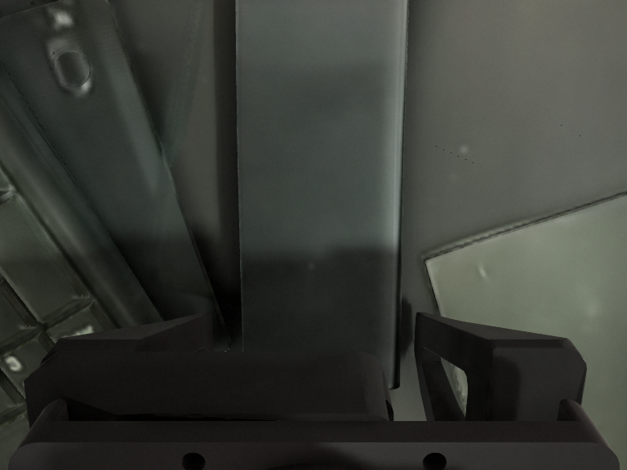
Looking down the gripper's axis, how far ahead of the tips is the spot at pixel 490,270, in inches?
0.3

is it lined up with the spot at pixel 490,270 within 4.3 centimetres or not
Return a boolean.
false

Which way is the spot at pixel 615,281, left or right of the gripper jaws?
right

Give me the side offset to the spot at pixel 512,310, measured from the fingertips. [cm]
6.7 right

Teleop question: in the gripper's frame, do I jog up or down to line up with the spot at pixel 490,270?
up

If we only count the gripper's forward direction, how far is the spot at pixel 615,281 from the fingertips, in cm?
0.8

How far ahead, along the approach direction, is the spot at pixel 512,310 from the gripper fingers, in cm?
0.6

